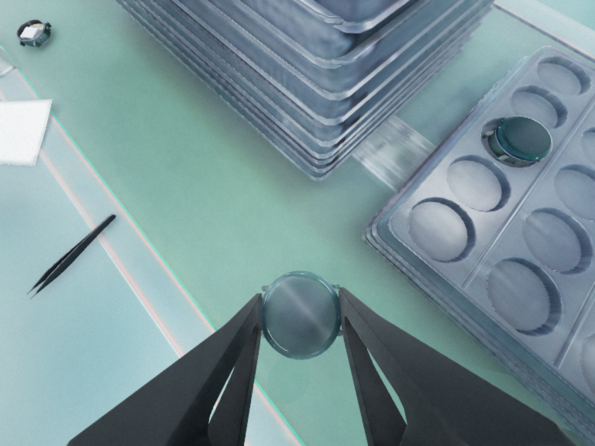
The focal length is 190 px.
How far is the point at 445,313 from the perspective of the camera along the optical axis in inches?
6.45

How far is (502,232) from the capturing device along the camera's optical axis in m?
0.14

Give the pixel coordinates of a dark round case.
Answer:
(39,32)

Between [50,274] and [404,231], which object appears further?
[50,274]

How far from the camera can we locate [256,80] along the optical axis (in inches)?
5.97

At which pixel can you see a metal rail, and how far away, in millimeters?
(396, 162), 209 millimeters

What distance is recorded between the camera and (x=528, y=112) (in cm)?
17.8

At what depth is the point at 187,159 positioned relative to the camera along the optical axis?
0.23m

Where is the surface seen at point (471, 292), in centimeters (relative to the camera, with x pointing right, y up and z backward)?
(12.1, -4.8, -12.9)

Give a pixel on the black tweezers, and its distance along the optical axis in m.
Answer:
(67,257), 0.201 m

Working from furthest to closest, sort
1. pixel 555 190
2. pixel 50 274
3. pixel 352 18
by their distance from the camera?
pixel 50 274
pixel 555 190
pixel 352 18

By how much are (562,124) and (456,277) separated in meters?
0.18

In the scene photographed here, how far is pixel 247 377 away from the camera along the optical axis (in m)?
0.08

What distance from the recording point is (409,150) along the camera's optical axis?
211 millimetres

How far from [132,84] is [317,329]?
1.266 ft

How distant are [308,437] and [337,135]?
0.26 meters

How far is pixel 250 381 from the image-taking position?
8.1 centimetres

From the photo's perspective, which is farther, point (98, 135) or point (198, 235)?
point (98, 135)

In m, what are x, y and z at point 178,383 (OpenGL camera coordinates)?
(-0.029, -0.039, -0.045)

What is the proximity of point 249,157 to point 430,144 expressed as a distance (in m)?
0.21
